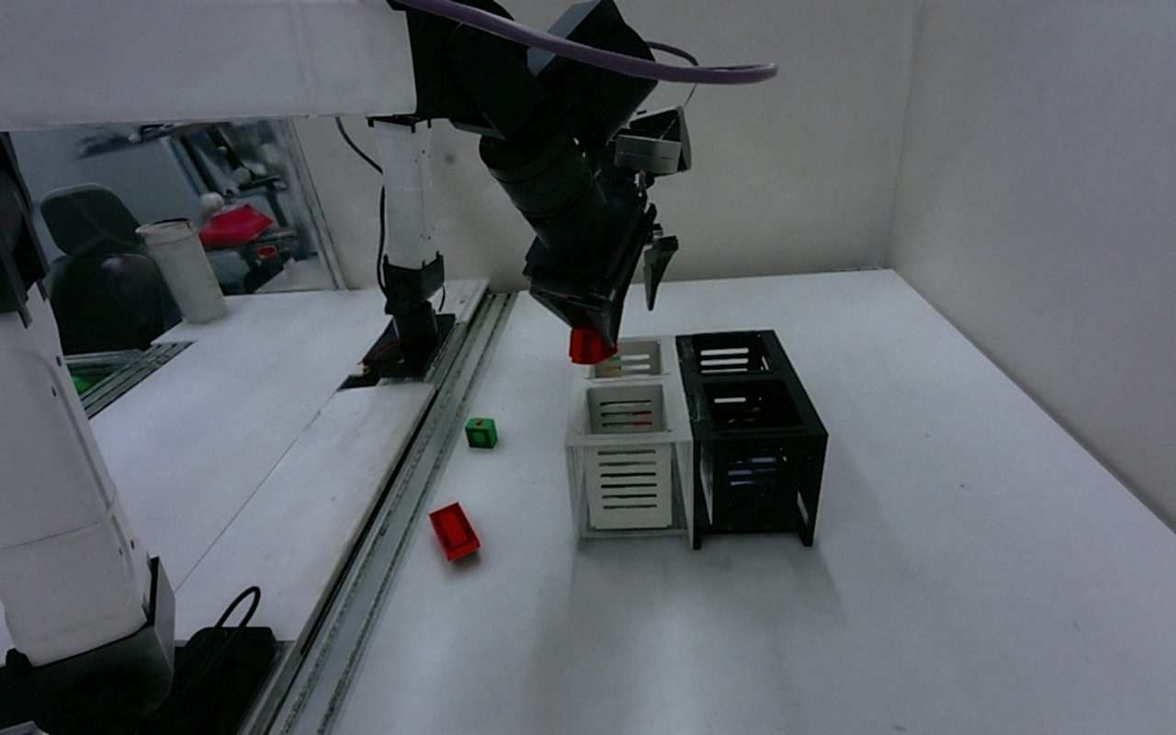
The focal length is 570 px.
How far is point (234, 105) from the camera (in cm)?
26.2
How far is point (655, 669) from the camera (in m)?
0.44
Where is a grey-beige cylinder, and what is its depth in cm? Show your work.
Location: (201, 302)
Edge pixels: (161, 220), (205, 322)
Span in the image = sqrt((205 - 161)**2 + (322 - 220)**2) = 111 px
Real span ~ 20.3 cm
Distance = focal length * real span / span in the image = 570 * 20.3 / 111 = 104.2 cm
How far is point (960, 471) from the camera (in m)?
0.60
